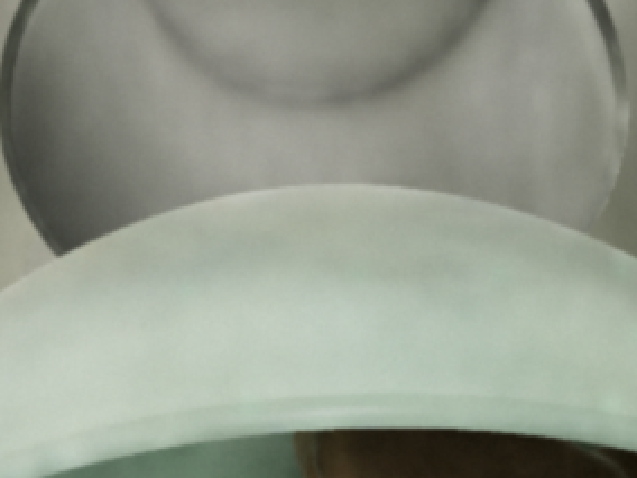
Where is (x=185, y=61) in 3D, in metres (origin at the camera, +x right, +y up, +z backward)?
(-0.034, 0.045, -0.263)

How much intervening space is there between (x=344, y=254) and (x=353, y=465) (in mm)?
36

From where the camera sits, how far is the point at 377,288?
0.08 metres

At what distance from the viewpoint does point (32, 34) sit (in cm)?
17.5

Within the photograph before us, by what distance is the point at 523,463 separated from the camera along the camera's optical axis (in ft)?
0.35

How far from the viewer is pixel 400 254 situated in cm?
8.1

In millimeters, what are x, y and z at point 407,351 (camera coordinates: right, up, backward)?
(6, -8, -71)

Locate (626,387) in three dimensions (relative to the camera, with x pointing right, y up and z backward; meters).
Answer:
(0.022, -0.010, -0.073)

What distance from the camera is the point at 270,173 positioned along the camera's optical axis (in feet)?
0.83

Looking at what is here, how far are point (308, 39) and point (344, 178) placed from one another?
0.04m

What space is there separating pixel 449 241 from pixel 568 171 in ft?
0.40

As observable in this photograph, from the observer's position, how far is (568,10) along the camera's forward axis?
0.638 ft

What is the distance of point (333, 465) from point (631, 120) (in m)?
0.14

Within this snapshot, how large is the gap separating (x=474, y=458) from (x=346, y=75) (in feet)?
0.58

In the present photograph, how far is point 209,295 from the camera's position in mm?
77

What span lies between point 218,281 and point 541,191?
0.457ft

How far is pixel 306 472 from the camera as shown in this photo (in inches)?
4.97

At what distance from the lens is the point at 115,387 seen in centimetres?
7.2
